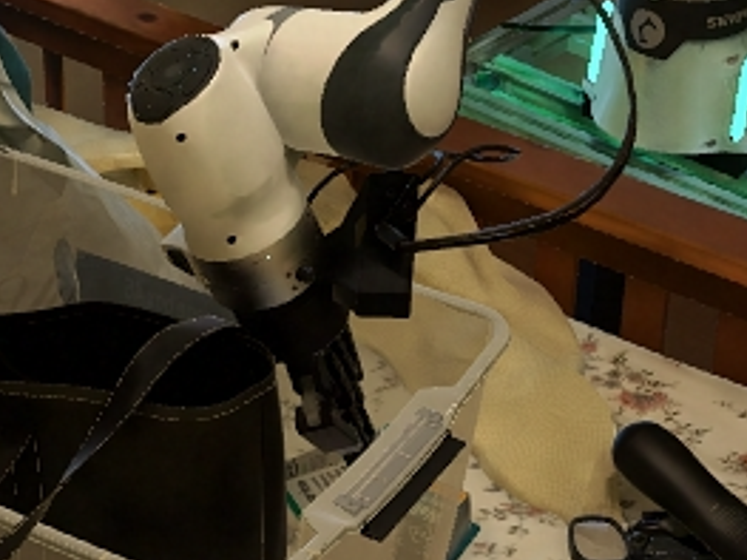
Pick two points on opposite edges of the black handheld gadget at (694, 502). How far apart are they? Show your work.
Physical size ≈ 4.2 cm
Edge pixels: (679, 520), (716, 480)
Apparent size = sqrt((716 - 679)^2 + (520 - 480)^2) = 54 px
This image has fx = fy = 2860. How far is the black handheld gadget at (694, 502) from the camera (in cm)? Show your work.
Distance from the camera = focal length * physical size / apparent size = 2860 * 4.2 / 54 = 222.4 cm
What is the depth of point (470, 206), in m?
2.505
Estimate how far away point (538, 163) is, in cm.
244.7
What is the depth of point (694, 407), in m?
2.342
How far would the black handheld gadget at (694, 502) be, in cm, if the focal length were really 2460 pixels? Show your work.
Distance from the camera = focal length * physical size / apparent size = 2460 * 4.2 / 54 = 191.3 cm
